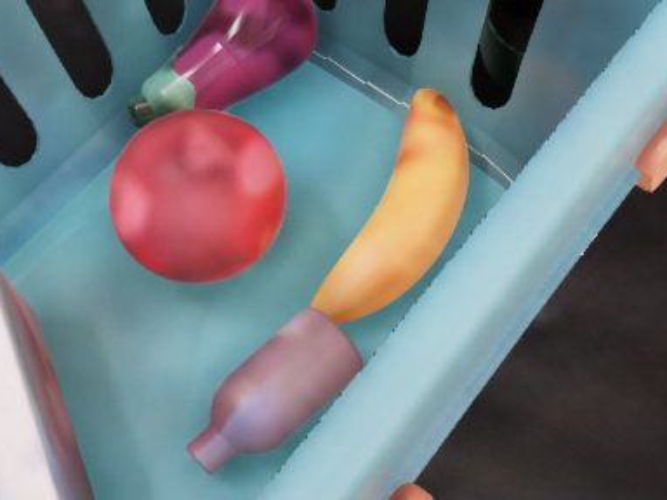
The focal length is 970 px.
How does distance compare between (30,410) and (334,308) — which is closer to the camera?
(30,410)

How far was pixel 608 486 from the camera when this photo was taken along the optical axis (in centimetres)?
23.5

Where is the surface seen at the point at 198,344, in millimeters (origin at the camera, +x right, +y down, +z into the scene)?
(-35, 25, 257)

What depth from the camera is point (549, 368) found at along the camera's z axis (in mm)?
250

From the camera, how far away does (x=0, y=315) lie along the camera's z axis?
0.731 feet

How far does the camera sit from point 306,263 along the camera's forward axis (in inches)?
10.49

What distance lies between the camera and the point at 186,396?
0.251 meters

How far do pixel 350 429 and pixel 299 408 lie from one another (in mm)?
120

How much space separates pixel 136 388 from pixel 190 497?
0.033m

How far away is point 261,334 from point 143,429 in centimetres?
3.8

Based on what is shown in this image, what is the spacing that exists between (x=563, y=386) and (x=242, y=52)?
12.5 centimetres

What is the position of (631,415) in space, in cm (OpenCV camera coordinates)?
(7.5, 4.2, 24.3)

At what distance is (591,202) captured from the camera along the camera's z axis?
12.9 centimetres

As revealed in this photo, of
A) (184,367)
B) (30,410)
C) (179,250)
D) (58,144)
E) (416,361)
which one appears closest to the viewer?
(416,361)

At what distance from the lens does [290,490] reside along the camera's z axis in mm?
108

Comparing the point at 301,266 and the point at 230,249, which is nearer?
the point at 230,249

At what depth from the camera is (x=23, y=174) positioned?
0.274 m
